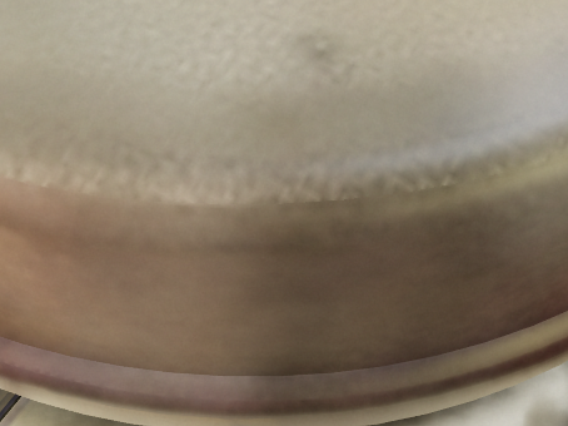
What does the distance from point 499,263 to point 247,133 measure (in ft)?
0.114

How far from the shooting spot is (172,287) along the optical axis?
8.2 centimetres

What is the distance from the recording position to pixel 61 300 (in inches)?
3.42

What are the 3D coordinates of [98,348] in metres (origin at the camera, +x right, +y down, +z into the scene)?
(-0.026, 0.019, 0.095)

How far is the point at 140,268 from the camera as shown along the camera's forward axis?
8.0 cm

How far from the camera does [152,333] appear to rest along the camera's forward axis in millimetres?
90

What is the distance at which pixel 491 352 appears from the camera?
9.9 centimetres

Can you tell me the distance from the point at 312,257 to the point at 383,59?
2.5 centimetres

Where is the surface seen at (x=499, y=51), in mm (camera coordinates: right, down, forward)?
(26, -19, 83)

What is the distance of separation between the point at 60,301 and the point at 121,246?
0.016 metres

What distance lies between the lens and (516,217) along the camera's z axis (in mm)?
80

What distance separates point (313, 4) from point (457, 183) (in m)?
0.029

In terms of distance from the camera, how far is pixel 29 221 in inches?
3.06

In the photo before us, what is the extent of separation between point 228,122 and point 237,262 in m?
0.016

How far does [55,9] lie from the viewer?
8.6cm

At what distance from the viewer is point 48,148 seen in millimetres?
77

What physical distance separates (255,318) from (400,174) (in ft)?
0.084

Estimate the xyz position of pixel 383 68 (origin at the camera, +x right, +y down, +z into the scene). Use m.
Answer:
(0.012, -0.017, 0.082)
